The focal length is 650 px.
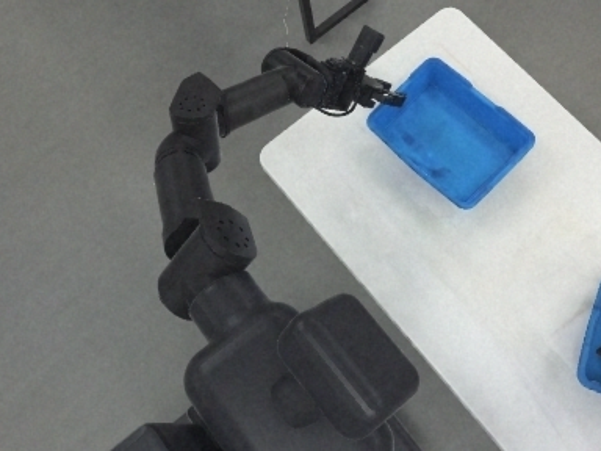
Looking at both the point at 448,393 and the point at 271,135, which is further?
the point at 271,135

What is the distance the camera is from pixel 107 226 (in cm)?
238.4

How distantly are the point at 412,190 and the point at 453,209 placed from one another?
10.3 cm

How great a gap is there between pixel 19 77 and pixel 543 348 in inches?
87.84

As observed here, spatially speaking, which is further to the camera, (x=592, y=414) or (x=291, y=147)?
(x=291, y=147)

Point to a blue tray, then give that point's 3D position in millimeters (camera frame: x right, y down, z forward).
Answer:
(451,122), at (360, -244, 1530)

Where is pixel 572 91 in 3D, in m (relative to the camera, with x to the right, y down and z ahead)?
(0.981, -0.483, 2.310)

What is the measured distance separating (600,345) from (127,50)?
2.040 meters

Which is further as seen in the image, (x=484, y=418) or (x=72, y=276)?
(x=72, y=276)

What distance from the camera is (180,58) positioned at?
2544 millimetres

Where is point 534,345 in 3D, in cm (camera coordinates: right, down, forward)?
(50.0, 25.6, 136.9)

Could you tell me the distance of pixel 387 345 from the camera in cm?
73.3

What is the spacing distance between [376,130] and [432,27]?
354mm

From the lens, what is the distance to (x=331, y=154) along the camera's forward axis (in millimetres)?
1548

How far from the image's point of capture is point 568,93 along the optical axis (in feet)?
7.577

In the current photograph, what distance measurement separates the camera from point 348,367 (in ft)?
2.250

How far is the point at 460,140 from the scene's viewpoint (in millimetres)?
1516

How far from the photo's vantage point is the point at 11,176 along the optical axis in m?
2.489
